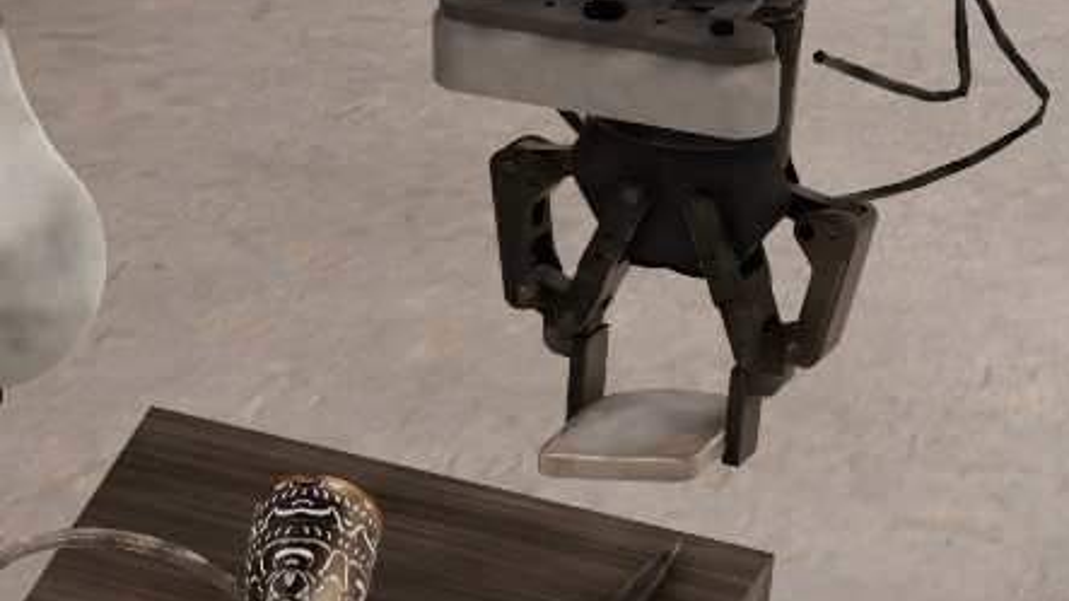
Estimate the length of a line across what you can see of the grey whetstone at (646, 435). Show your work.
Physical size ≈ 6.3 cm
Endpoints: (553, 435), (726, 435)
Size in the image = 726 − 553 = 173 px
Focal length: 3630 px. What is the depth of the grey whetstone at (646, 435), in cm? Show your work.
Depth = focal length × physical size / size in the image = 3630 × 6.3 / 173 = 132.2 cm
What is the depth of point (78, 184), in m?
1.508
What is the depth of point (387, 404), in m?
2.311
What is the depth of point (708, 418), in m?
1.336
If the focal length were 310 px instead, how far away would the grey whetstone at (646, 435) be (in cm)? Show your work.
Depth = focal length × physical size / size in the image = 310 × 6.3 / 173 = 11.3 cm
